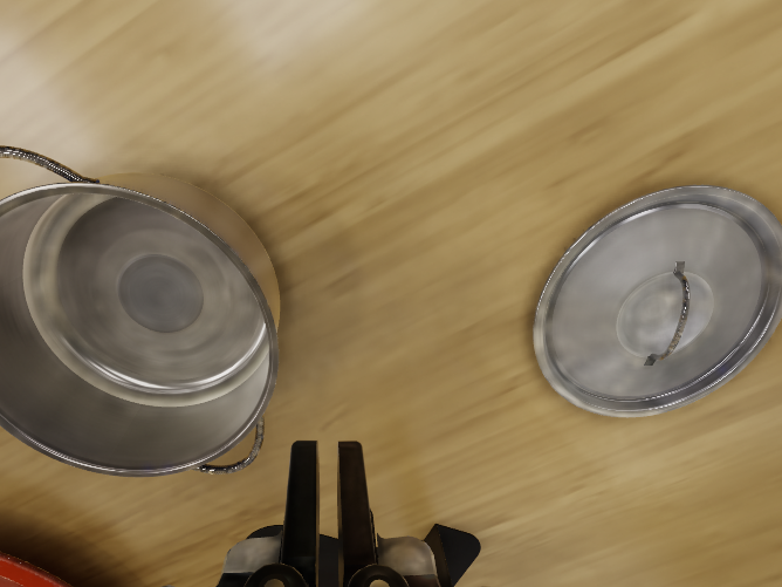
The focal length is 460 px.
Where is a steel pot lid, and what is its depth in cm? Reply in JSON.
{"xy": [629, 291], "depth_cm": 21.6}
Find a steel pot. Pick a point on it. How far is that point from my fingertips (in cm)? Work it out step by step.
Where the fingertips would meet: pixel (329, 470), depth: about 12.9 cm
Steel pot: pixel (132, 347), depth: about 23.1 cm
Ahead = object depth - fingertip depth = 23.1 - 12.9 = 10.2 cm
Right of the fingertips: about -9.9 cm
Down from the fingertips: about -2.6 cm
Distance = sqrt(ahead^2 + right^2 + down^2) = sqrt(10.2^2 + (-9.9)^2 + (-2.6)^2) = 14.5 cm
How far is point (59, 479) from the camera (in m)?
0.267
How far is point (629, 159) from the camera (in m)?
0.200
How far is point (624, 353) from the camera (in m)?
0.229
